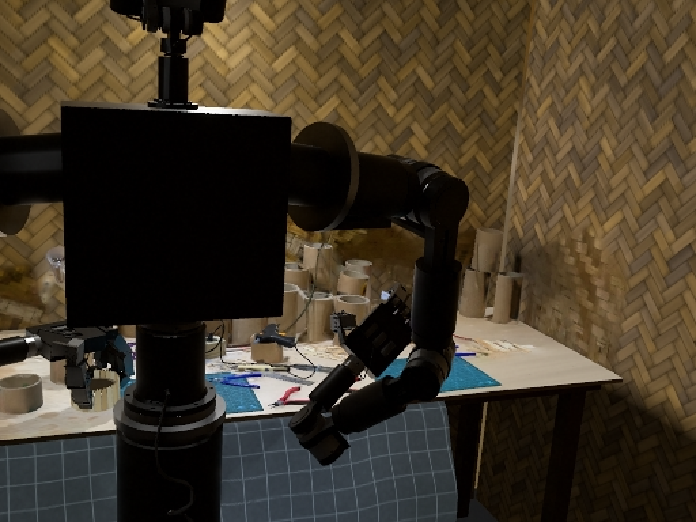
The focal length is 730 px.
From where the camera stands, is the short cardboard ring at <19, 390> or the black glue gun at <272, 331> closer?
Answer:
the short cardboard ring
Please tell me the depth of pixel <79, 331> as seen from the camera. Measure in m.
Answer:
1.49 metres
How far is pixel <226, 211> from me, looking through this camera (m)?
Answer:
0.97 metres
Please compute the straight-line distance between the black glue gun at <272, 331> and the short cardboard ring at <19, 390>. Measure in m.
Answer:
0.62 metres
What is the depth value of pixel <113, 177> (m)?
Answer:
0.91 metres
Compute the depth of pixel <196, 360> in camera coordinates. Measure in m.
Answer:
1.06 metres
